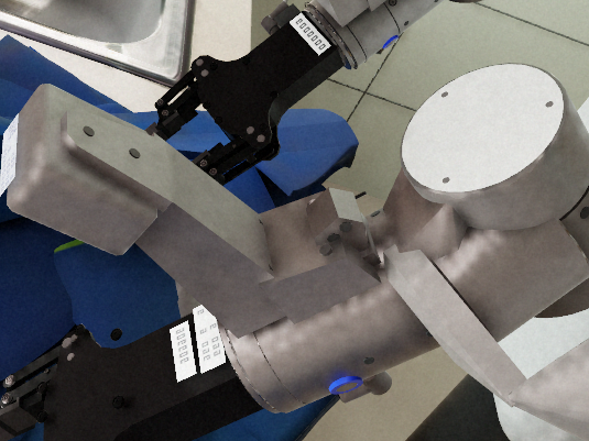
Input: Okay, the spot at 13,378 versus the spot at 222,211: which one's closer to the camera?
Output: spot at 222,211
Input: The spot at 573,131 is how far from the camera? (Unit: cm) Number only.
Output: 34.8
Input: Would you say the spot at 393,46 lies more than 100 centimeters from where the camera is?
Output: Yes
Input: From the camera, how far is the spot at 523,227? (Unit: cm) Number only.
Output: 35.6
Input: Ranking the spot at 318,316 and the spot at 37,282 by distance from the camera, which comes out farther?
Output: spot at 37,282
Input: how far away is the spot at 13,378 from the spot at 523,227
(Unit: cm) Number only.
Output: 24.3
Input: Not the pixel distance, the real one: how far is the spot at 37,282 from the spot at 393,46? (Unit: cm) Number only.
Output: 163.9
